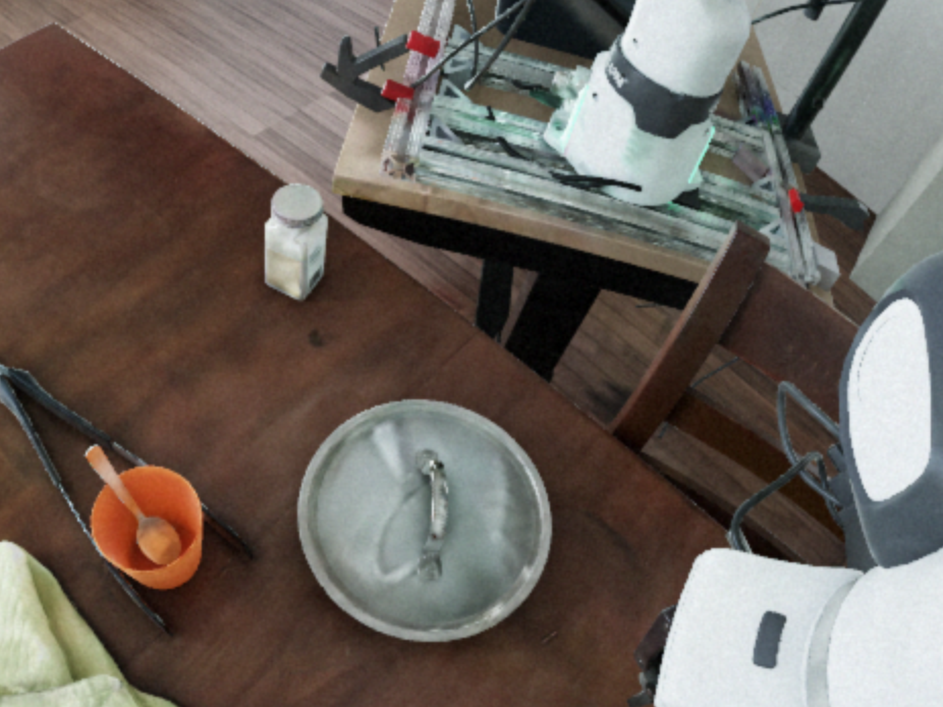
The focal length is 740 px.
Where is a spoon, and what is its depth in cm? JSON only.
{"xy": [157, 540], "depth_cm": 53.3}
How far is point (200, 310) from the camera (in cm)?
66.0
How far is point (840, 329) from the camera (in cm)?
51.6
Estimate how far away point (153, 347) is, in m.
0.64
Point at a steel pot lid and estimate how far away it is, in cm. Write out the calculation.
Pixel: (463, 542)
Edge pixels: (334, 430), (515, 611)
Apparent size = √((515 − 334)² + (611 − 430)²) = 256 px
True size ≈ 19.4 cm
Distance from the camera = focal length × true size / apparent size = 740 × 19.4 / 256 = 56.1 cm
